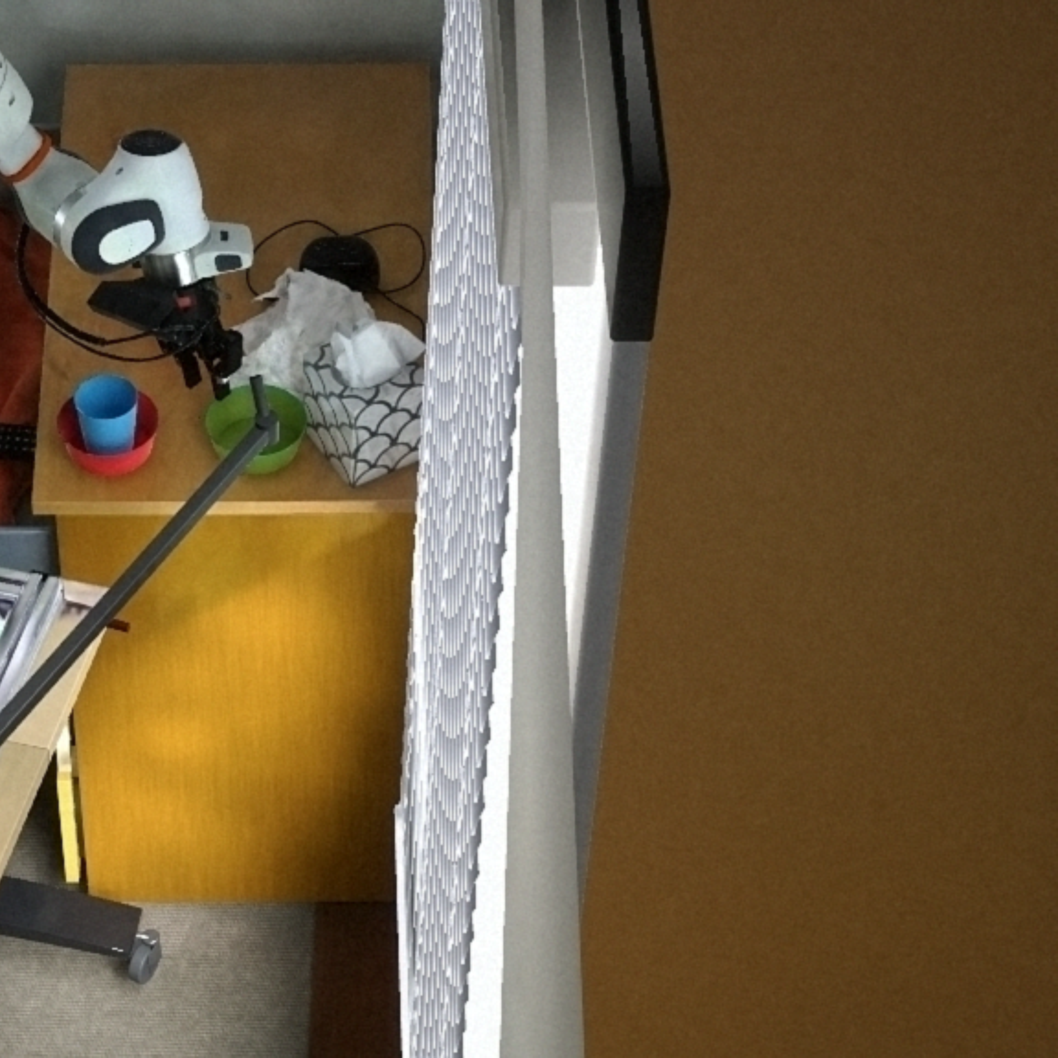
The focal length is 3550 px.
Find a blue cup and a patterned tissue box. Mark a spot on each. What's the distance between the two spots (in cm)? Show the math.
Blue cup: pixel (114, 425), depth ≈ 416.3 cm
Patterned tissue box: pixel (364, 443), depth ≈ 414.8 cm
Offset in the image plane ≈ 29.4 cm
Depth offset = 416.3 − 414.8 = 1.5 cm
Straight-line distance = √(offset in the image plane² + depth offset²) = √(29.4² + 1.5²) = 29.4 cm
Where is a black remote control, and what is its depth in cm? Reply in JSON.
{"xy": [15, 436], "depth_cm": 452.0}
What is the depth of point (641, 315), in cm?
226.3
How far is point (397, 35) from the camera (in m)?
4.788
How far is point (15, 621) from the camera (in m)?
4.039
